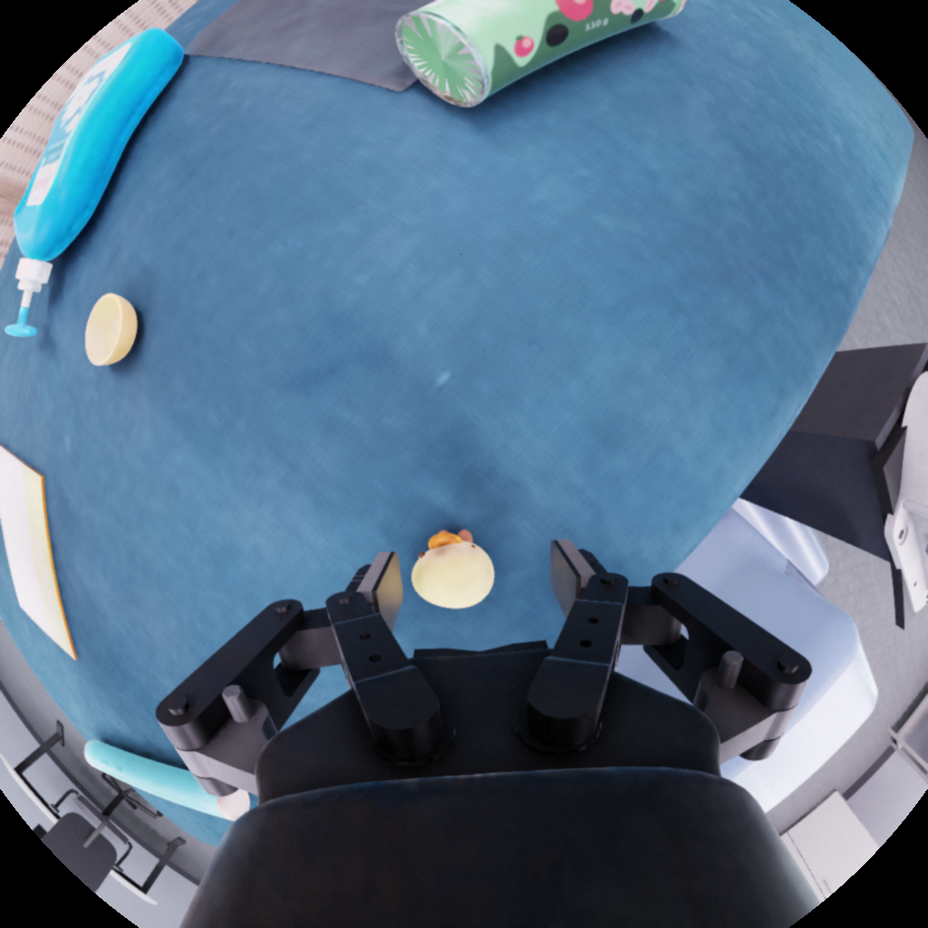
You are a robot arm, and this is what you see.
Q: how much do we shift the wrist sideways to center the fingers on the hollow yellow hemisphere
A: 253 mm left
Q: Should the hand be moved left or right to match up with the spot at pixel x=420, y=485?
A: Left
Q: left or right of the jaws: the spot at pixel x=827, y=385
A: Right
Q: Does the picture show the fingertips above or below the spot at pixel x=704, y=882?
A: Above
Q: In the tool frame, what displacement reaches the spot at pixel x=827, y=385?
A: 348 mm right; 100 mm up; 124 mm forward
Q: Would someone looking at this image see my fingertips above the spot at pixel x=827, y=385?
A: No
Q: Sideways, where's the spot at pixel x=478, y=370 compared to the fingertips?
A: 2 mm right
